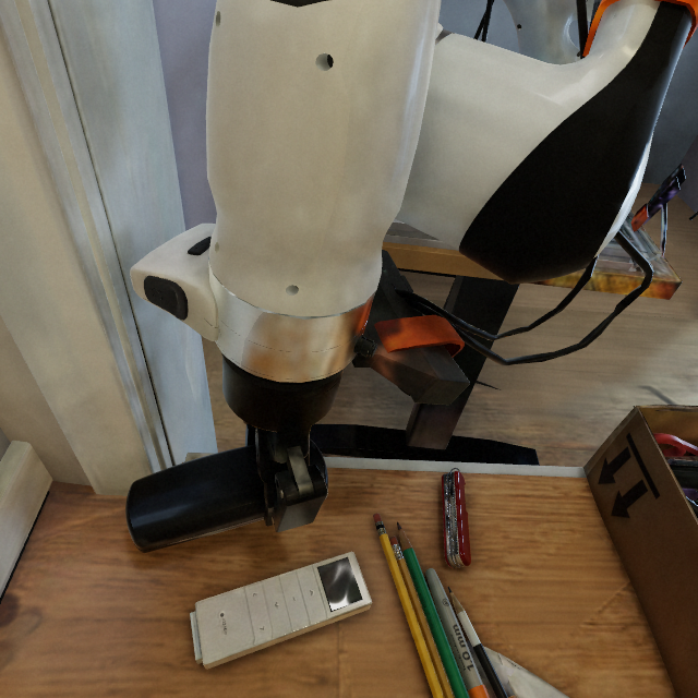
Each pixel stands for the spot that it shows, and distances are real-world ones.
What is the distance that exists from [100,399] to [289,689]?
245 millimetres

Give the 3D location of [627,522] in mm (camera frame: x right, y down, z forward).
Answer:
(248, 155, 427)

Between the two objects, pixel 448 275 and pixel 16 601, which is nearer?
pixel 16 601

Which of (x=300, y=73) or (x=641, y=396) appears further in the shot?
(x=641, y=396)

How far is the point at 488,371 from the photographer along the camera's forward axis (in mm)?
1636

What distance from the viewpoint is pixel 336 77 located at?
0.15 m

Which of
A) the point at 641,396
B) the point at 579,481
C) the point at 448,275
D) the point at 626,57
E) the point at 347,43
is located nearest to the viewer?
the point at 347,43

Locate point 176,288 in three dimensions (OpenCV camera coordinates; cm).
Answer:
(-8.9, -3.1, 24.8)

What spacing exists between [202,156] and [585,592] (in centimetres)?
172.7

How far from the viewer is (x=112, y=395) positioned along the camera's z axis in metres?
0.33

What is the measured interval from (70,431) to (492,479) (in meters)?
0.38

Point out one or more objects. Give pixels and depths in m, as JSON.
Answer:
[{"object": "long yellow pencil", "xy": [428, 665], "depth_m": 0.354}, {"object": "red pocketknife", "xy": [455, 519], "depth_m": 0.424}, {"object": "black glasses case", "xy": [179, 490], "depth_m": 0.365}, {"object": "grey marker", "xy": [464, 651], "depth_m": 0.359}, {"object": "green pencil", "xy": [423, 588], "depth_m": 0.391}, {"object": "white remote control", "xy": [310, 606], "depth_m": 0.368}]

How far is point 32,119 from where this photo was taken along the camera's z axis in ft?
0.65

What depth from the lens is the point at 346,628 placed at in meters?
0.37

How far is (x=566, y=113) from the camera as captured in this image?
0.662 ft

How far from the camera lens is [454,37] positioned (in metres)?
0.23

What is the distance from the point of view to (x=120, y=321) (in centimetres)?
29.6

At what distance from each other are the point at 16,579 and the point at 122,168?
326mm
